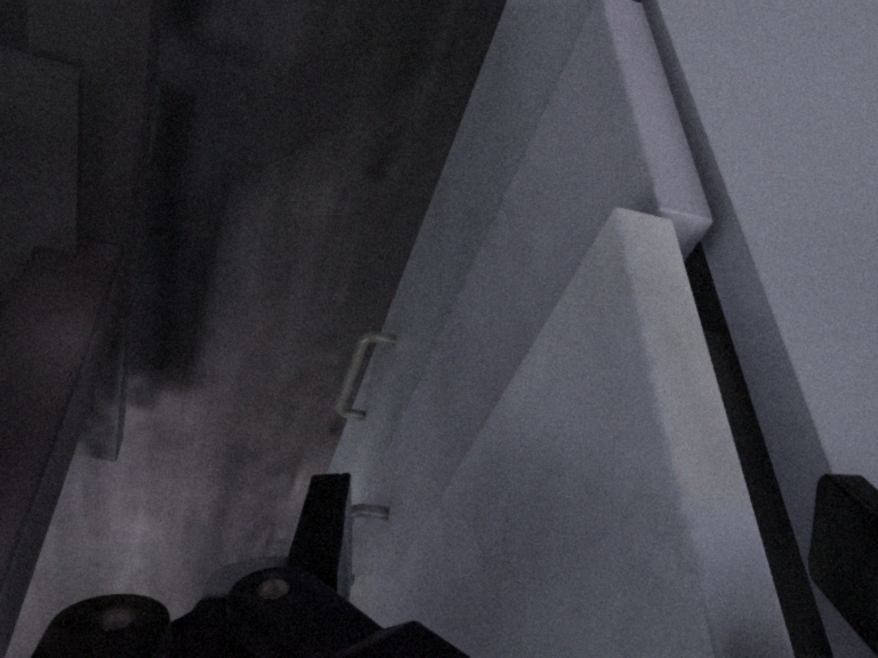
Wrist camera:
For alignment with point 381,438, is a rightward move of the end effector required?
No.
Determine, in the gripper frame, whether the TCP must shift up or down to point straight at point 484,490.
Down.
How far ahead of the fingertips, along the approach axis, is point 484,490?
12 cm.
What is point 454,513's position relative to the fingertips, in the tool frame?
Left 2 cm, then down 8 cm, then forward 15 cm.
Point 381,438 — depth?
61 cm.
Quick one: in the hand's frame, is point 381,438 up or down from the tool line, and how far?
Down 15 cm.
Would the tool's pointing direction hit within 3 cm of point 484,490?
No.
